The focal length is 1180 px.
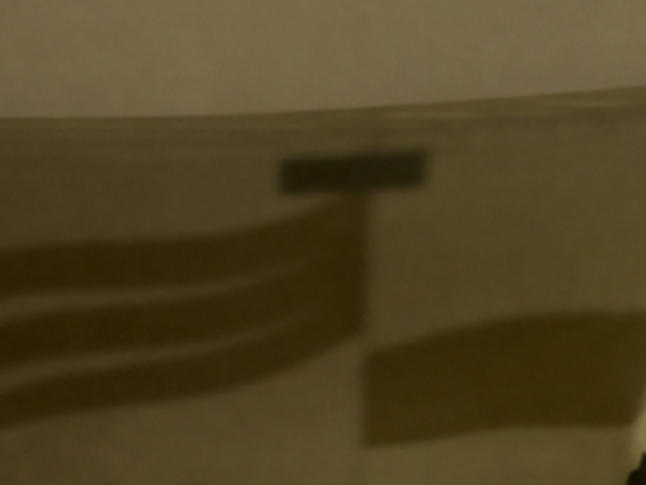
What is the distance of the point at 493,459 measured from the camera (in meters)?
0.10

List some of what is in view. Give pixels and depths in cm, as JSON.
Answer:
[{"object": "striped sachet", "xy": [325, 320], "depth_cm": 8.3}]

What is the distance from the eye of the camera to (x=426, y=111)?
73 mm

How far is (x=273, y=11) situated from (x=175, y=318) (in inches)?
1.71

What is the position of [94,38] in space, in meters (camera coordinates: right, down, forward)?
(-0.023, -0.020, 0.115)

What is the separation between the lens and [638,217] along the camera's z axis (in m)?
0.08

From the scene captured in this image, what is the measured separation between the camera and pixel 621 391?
3.65 inches

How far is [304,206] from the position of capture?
77mm

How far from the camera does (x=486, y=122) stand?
0.07 metres

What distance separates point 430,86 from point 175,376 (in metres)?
0.05

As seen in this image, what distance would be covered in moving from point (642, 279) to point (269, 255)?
0.03 meters

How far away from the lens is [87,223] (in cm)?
7.6

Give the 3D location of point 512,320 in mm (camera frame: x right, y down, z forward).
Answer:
(13, 5, 86)

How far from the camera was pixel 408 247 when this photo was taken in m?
0.08
